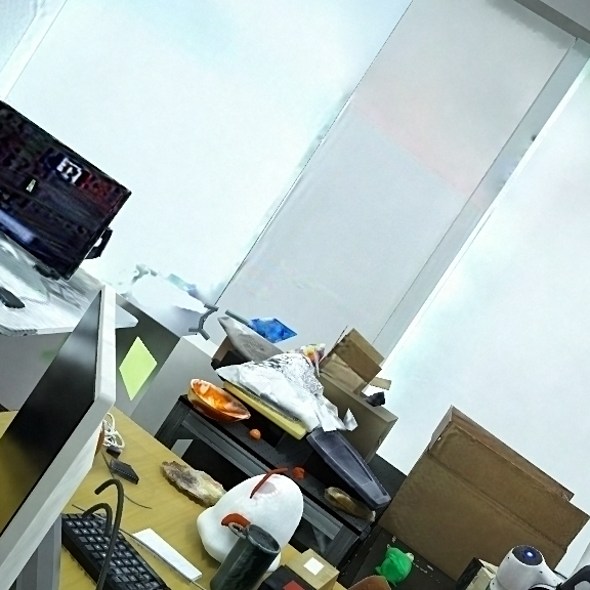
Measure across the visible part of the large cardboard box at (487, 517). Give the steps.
Real span ≈ 51.4 cm
Edges: (414, 464), (556, 567)
Span in the image = √((556 - 414)² + (567 - 464)²) = 175 px
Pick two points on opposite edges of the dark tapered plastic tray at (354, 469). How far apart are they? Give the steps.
Real span ≈ 28.9 cm
Edges: (315, 430), (388, 503)
Span in the image = √((388 - 315)² + (503 - 430)²) = 103 px
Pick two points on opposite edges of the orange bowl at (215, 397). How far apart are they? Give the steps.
Real span ≈ 17.2 cm
Edges: (189, 390), (246, 418)
Span in the image = √((246 - 189)² + (418 - 390)²) = 64 px
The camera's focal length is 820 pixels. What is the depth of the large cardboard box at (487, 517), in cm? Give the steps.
Depth = focal length × real span / span in the image = 820 × 51.4 / 175 = 240.8 cm
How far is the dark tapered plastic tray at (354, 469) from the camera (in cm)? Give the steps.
Depth = focal length × real span / span in the image = 820 × 28.9 / 103 = 230.1 cm
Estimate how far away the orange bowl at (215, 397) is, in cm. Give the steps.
Depth = focal length × real span / span in the image = 820 × 17.2 / 64 = 220.4 cm
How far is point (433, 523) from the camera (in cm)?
250.8
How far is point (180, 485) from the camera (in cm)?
183.0
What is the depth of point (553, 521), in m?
2.446
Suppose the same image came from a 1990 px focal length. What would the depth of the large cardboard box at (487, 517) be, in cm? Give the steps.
Depth = focal length × real span / span in the image = 1990 × 51.4 / 175 = 584.5 cm
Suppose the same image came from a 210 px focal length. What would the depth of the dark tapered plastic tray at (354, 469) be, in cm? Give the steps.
Depth = focal length × real span / span in the image = 210 × 28.9 / 103 = 58.9 cm
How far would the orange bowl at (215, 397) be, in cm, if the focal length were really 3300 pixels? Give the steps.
Depth = focal length × real span / span in the image = 3300 × 17.2 / 64 = 886.9 cm
